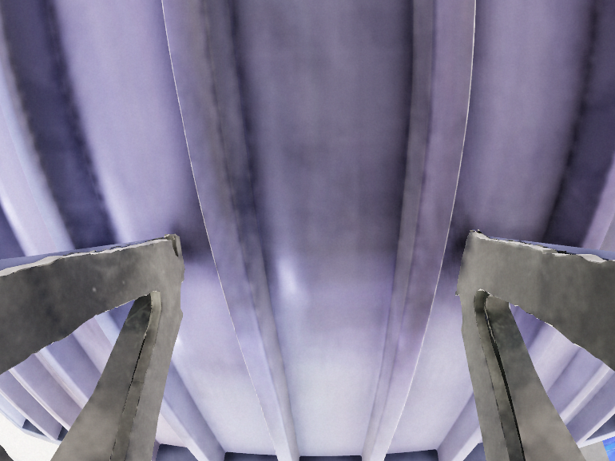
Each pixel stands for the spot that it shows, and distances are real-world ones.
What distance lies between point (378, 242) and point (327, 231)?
0.01 m

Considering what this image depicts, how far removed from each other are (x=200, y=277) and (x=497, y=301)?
6.8 centimetres

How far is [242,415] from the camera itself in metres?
0.14

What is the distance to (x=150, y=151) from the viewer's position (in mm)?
70

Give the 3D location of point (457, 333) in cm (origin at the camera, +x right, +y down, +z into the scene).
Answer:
(4.3, 3.0, 9.8)

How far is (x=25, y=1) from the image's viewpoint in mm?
45

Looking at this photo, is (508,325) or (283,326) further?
(283,326)

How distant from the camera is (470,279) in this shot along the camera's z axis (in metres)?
0.07

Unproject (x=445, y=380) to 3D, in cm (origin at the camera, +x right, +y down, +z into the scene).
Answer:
(4.6, 5.1, 11.3)

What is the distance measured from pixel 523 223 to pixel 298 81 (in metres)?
0.06

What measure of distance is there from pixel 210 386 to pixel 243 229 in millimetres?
82

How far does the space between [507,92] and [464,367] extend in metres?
0.09

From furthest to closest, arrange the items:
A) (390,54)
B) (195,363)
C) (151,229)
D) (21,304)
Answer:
(195,363) > (151,229) > (390,54) > (21,304)

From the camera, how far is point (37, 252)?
90 millimetres

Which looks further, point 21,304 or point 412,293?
point 412,293

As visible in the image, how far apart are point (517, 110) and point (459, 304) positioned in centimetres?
5.2

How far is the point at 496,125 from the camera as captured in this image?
0.06 m

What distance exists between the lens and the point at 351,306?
9.2 cm

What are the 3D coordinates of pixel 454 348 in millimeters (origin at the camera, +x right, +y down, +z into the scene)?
(44, 36, 102)

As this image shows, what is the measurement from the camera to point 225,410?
133mm

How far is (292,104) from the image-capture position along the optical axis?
0.06 meters

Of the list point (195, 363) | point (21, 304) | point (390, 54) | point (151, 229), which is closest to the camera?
point (21, 304)

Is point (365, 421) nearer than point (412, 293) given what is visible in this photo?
No
